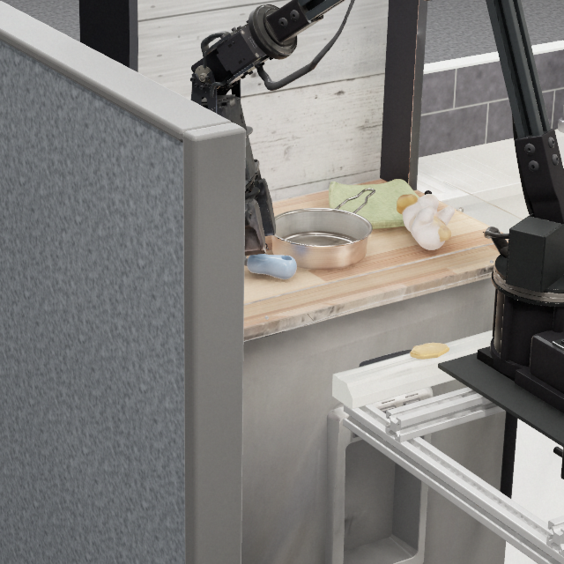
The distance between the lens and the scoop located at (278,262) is 160 cm.
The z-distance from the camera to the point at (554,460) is 188 cm.
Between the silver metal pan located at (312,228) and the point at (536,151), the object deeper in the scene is the silver metal pan located at (312,228).
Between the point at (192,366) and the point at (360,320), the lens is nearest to the point at (192,366).
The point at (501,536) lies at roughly 129 cm from the camera.
